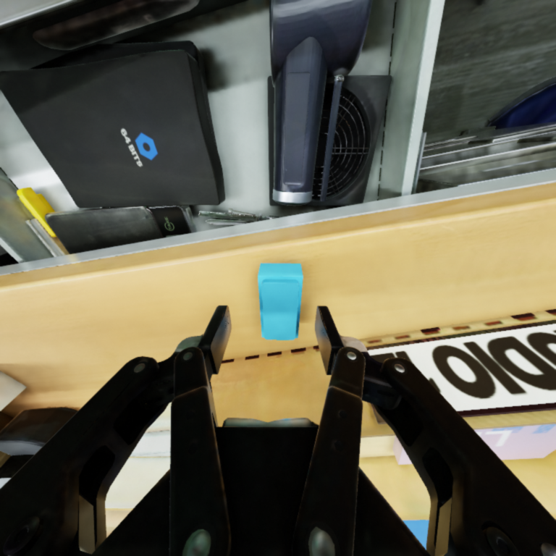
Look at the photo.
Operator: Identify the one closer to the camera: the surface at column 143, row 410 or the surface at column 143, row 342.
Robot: surface at column 143, row 410
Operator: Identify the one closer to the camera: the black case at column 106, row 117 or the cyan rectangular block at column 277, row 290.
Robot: cyan rectangular block
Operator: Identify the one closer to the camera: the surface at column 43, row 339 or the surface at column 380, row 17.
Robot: surface at column 380, row 17
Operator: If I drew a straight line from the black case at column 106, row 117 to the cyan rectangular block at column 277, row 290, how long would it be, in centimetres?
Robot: 25.6
